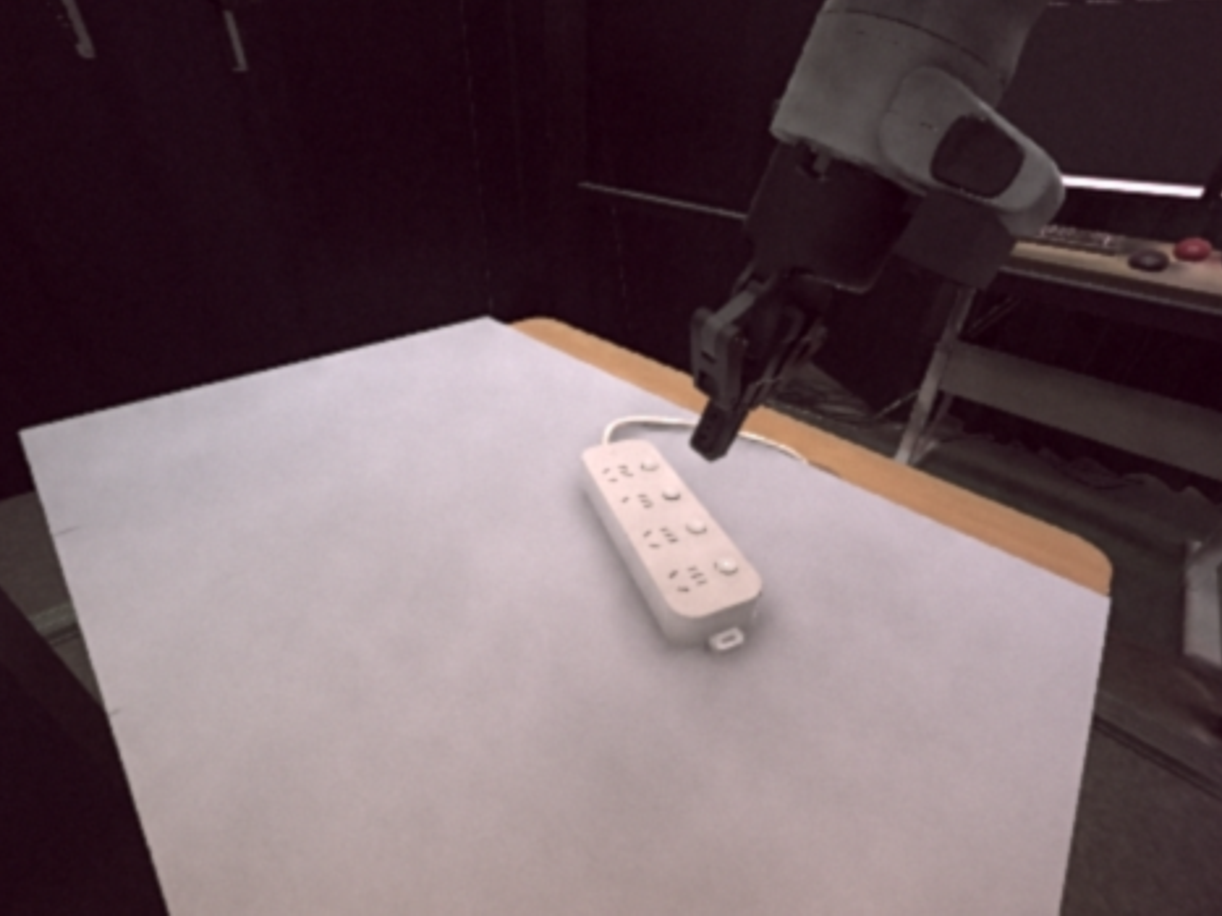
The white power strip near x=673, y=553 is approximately 73 mm in width.
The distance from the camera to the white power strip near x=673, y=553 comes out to 366 mm.
